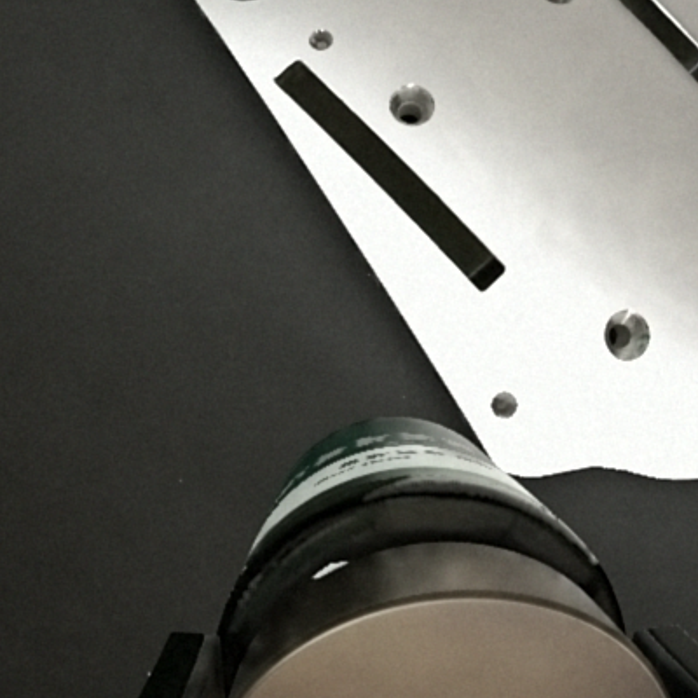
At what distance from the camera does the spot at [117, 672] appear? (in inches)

Around 9.4 inches.

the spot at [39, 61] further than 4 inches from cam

Yep.

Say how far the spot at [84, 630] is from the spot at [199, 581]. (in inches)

Around 2.1 inches.

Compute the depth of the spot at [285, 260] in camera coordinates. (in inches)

Around 9.3 inches.

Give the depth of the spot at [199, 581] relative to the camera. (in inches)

Around 9.3 inches.

